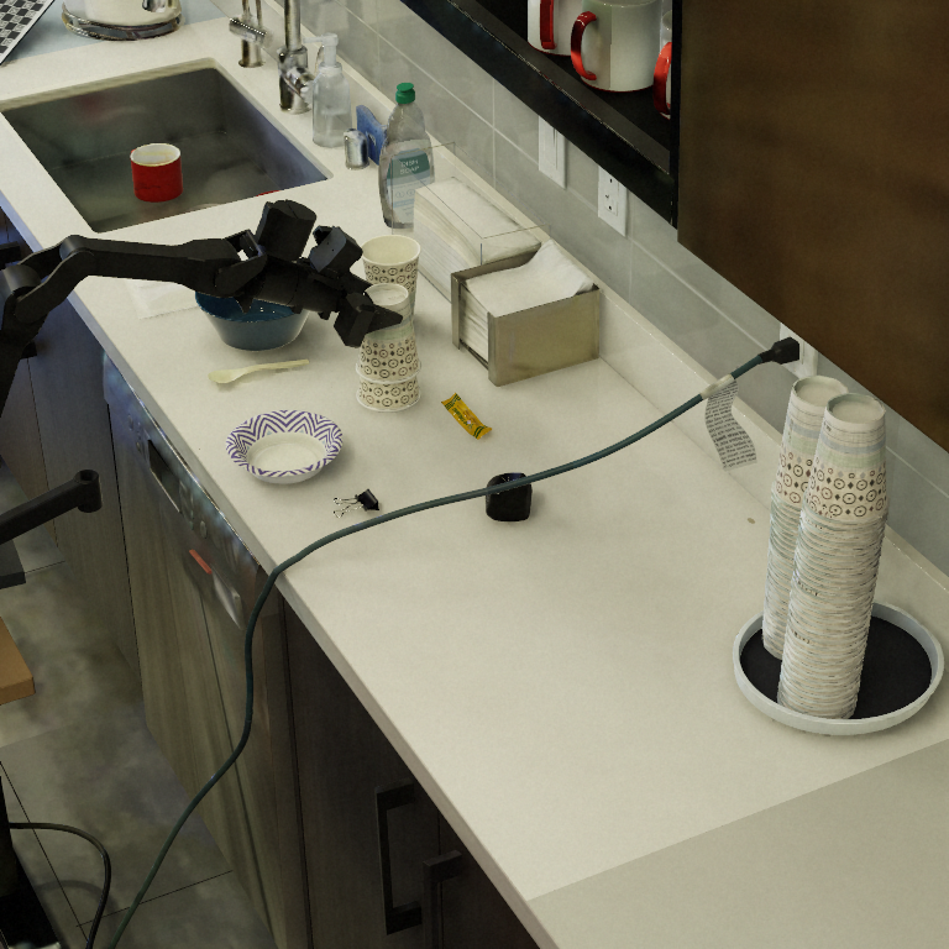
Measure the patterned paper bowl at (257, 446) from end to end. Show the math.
Real size ~ 14.8 cm
Opposite edges: (226, 447), (340, 447)
Size in pixels = 340 - 226 = 114 px
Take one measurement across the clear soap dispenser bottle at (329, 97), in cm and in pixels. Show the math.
Real size ~ 19.1 cm
Opposite edges: (323, 33), (334, 148)
Size in pixels = sqrt((334 - 323)**2 + (148 - 33)**2) = 116 px
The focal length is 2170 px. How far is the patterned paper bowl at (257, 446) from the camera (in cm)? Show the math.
Depth = focal length * real size / size in pixels = 2170 * 14.8 / 114 = 281.7 cm
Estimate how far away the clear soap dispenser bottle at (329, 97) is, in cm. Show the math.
Depth = focal length * real size / size in pixels = 2170 * 19.1 / 116 = 357.3 cm
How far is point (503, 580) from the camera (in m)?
2.62
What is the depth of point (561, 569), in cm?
263.1
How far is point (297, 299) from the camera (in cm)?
279.9
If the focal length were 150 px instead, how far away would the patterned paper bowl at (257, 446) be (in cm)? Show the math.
Depth = focal length * real size / size in pixels = 150 * 14.8 / 114 = 19.5 cm
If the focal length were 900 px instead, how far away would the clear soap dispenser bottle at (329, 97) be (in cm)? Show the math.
Depth = focal length * real size / size in pixels = 900 * 19.1 / 116 = 148.2 cm
